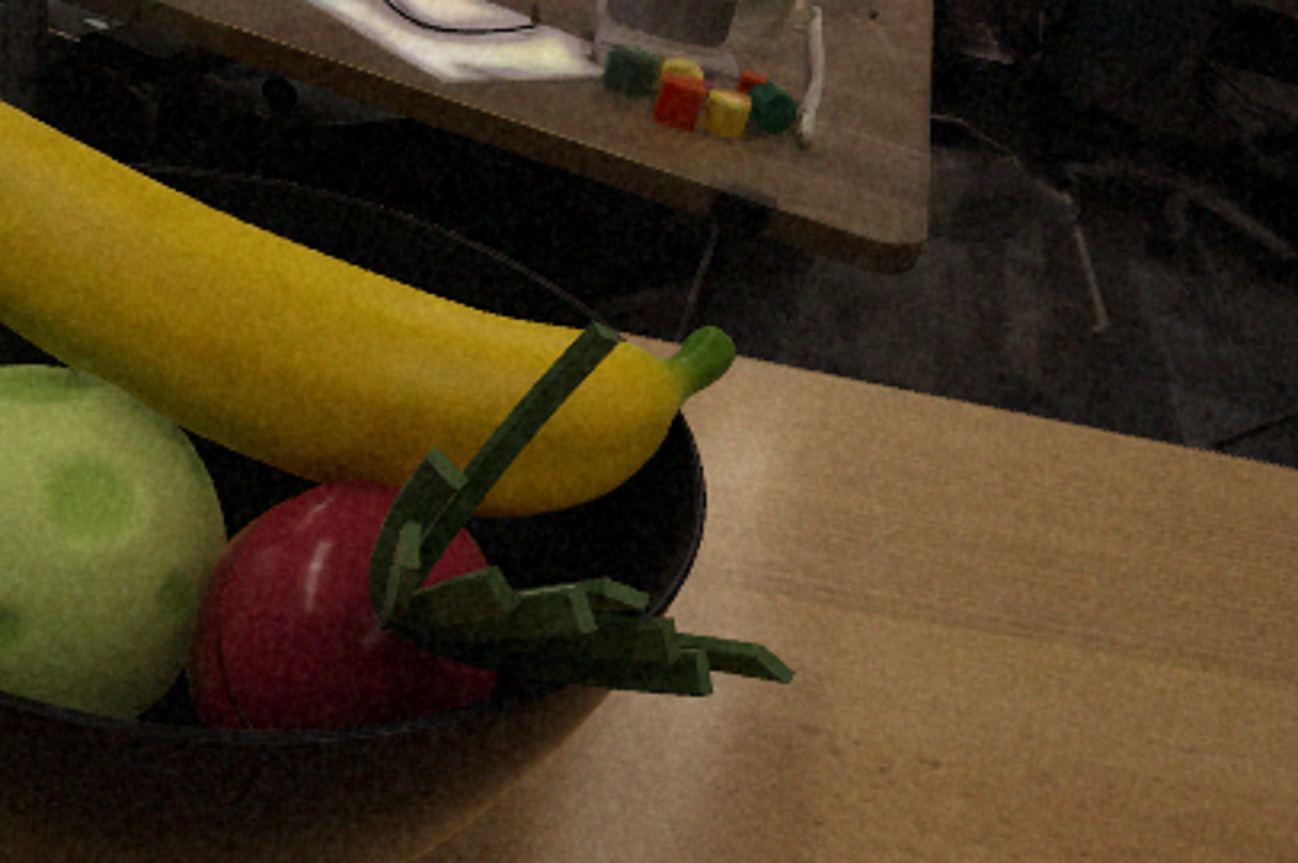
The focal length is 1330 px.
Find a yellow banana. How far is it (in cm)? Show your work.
Position in the image: (254, 372)
Edge pixels: (123, 389), (198, 201)
Apparent size = √((198 − 123)² + (389 − 201)²) = 202 px
Physical size ≈ 3.4 cm
Depth = focal length × physical size ÷ apparent size = 1330 × 3.4 ÷ 202 = 22.4 cm
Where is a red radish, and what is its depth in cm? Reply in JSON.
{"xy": [372, 602], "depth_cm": 19.9}
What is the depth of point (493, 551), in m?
0.291
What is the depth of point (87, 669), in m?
0.201
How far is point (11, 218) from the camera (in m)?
0.218
